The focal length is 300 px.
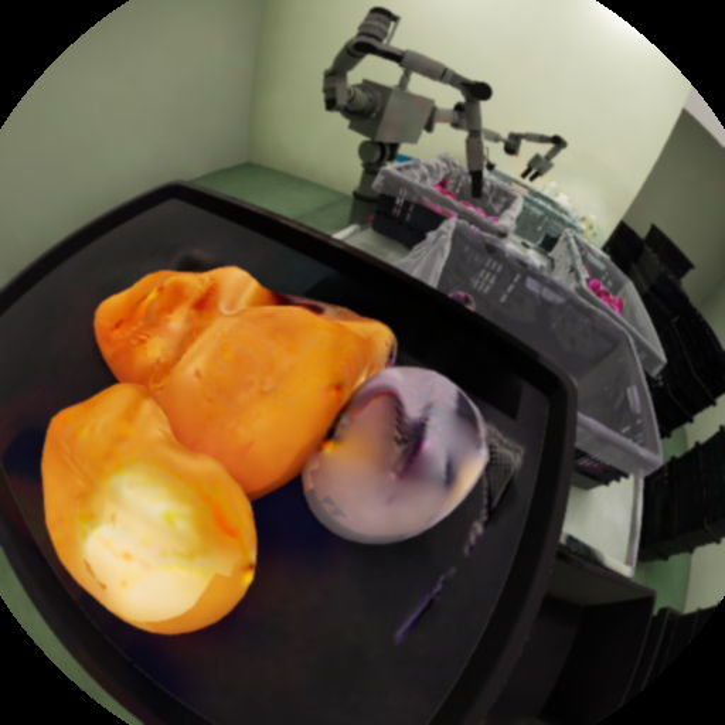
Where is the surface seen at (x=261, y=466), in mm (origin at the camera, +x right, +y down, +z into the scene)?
(-56, 58, 151)

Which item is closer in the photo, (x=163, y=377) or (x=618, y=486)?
(x=163, y=377)

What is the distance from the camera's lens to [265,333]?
18.4cm

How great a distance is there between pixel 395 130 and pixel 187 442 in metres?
1.32

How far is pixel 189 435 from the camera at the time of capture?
0.447 ft

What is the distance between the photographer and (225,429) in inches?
5.67

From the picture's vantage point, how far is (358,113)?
2.667ft

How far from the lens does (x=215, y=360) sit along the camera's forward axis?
15.4 cm

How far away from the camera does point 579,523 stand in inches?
17.90

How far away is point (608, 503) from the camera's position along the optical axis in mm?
491

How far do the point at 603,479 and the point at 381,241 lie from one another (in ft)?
2.89

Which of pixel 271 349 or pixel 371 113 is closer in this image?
pixel 271 349

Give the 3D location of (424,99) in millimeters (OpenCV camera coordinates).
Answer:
(256, -1091, 875)

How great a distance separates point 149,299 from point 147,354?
4.6cm

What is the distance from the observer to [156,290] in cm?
17.1

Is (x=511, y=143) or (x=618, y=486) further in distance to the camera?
(x=511, y=143)

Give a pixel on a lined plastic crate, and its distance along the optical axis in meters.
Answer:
[414,190], 0.698 meters

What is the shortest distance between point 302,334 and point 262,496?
10.3 cm
